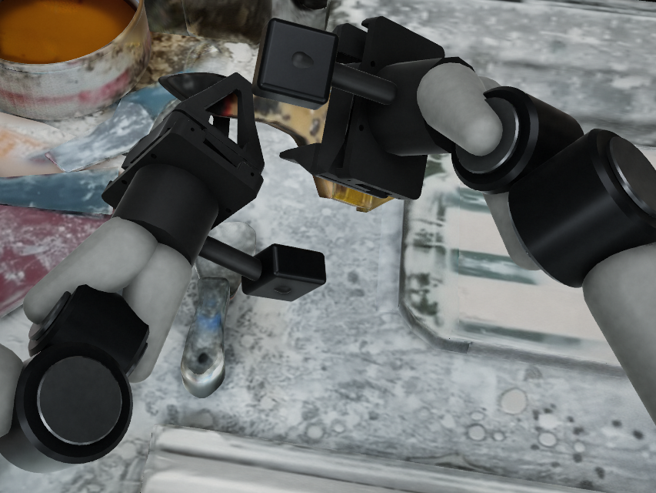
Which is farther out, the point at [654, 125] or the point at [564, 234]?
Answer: the point at [654, 125]
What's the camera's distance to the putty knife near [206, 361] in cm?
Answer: 81.2 centimeters
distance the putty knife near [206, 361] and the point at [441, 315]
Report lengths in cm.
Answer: 20.1 centimeters
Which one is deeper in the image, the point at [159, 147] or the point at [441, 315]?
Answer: the point at [441, 315]
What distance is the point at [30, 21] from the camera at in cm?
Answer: 103.0 centimeters
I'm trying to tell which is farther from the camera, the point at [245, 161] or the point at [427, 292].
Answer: the point at [427, 292]
